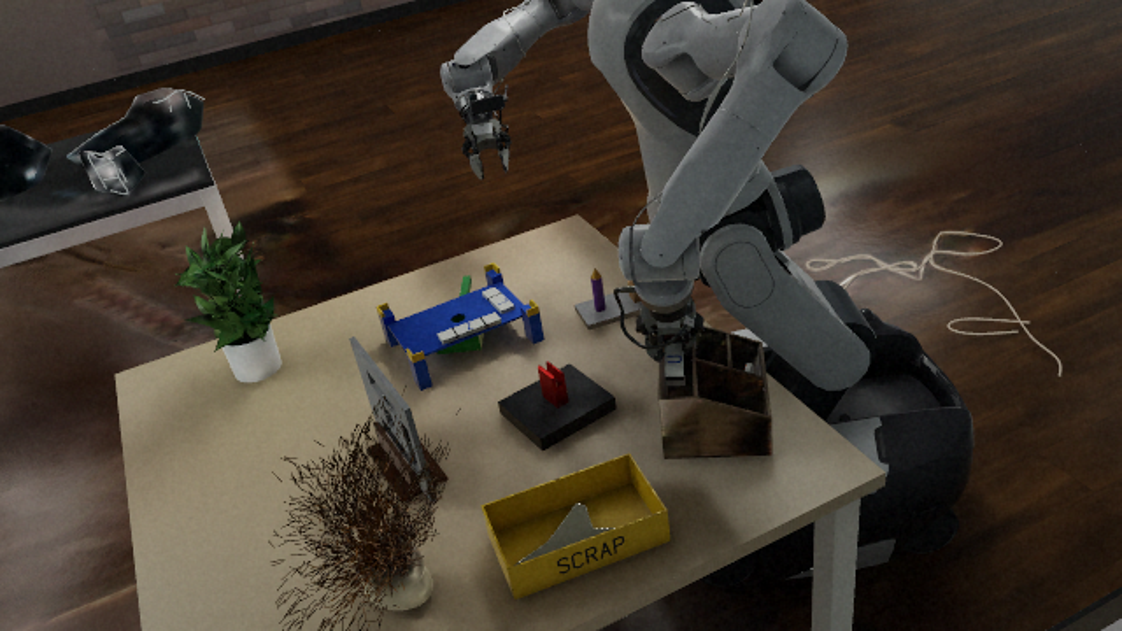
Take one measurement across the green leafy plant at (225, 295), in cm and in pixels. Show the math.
Actual size ~ 29.3 cm
Edge pixels: (203, 235), (257, 381)
Apparent size = sqrt((257 - 203)**2 + (381 - 235)**2) = 156 px
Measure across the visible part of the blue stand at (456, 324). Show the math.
Actual size ~ 23.8 cm
Edge pixels: (403, 347), (518, 299)
Apparent size = sqrt((518 - 403)**2 + (347 - 299)**2) = 125 px
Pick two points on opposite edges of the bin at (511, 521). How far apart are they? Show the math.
Actual size ~ 23.9 cm
Edge pixels: (496, 553), (655, 493)
Apparent size = sqrt((655 - 496)**2 + (553 - 493)**2) = 170 px
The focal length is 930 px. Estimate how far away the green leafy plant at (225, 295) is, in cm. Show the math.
Distance from the camera = focal length * actual size / apparent size = 930 * 29.3 / 156 = 174.7 cm
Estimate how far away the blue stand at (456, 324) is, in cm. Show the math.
Distance from the camera = focal length * actual size / apparent size = 930 * 23.8 / 125 = 177.1 cm
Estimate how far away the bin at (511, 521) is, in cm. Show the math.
Distance from the camera = focal length * actual size / apparent size = 930 * 23.9 / 170 = 130.7 cm
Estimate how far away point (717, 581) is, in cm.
211.2
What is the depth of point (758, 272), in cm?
182.7
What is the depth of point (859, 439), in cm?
198.0
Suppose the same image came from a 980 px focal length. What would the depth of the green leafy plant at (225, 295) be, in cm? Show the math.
Distance from the camera = focal length * actual size / apparent size = 980 * 29.3 / 156 = 184.1 cm
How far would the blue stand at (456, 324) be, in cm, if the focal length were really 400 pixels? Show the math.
Distance from the camera = focal length * actual size / apparent size = 400 * 23.8 / 125 = 76.2 cm
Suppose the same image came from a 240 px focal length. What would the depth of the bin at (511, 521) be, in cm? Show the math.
Distance from the camera = focal length * actual size / apparent size = 240 * 23.9 / 170 = 33.7 cm
